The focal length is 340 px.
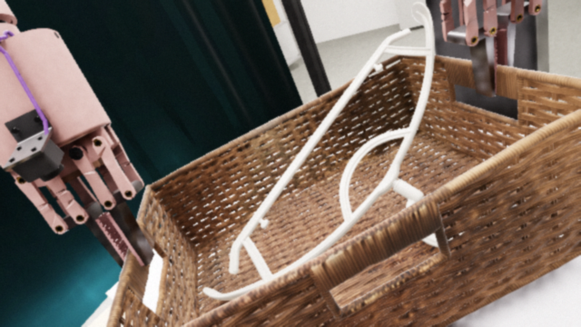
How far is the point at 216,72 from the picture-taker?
2120mm

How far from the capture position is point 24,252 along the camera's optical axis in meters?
1.363

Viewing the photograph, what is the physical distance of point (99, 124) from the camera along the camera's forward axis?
26.8 centimetres

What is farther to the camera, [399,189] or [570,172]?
[399,189]

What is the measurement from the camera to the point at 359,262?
8.18 inches

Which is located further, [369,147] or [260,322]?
[369,147]

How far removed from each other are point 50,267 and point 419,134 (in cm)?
162.1

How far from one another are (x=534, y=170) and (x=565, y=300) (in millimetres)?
139

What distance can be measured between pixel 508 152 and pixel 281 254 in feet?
0.846

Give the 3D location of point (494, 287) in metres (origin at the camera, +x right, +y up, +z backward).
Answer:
(0.157, -0.095, -0.258)

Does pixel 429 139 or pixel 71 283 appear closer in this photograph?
pixel 429 139

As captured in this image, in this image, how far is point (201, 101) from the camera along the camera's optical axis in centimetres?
207.4

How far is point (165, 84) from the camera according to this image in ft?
6.181

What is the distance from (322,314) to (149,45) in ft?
6.267

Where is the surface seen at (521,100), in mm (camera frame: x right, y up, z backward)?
(203, 56, -295)

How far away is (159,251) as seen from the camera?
1.172 feet

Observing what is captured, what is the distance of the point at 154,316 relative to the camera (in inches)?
11.17

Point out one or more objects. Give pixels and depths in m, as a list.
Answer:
- plastic clothes hanger [400, 187]: 0.326 m
